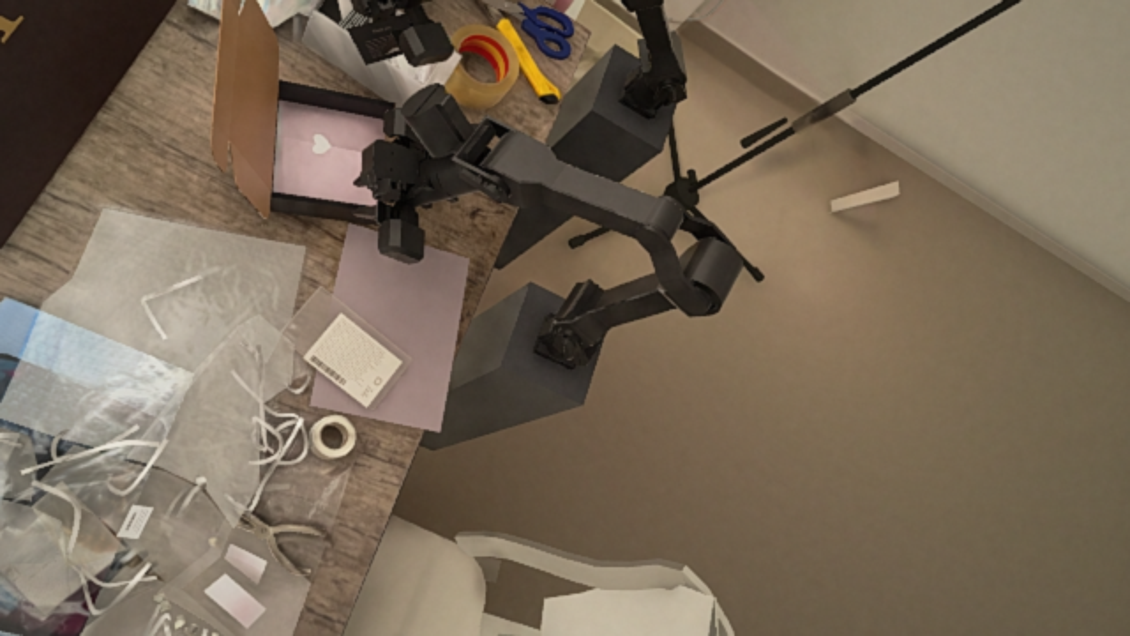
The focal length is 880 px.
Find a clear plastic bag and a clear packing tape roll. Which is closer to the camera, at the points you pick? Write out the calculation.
Clear plastic bag: at (329, 334), depth ≈ 113.0 cm
Clear packing tape roll: at (504, 68), depth ≈ 131.5 cm
Comparison: 113.0 < 131.5
Closer to the camera: clear plastic bag
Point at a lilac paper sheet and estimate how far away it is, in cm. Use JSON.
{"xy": [431, 315], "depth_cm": 120.5}
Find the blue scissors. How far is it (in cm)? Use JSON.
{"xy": [537, 34], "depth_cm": 137.7}
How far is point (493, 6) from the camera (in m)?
1.353
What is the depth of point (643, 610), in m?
1.239
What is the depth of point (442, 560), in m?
1.418
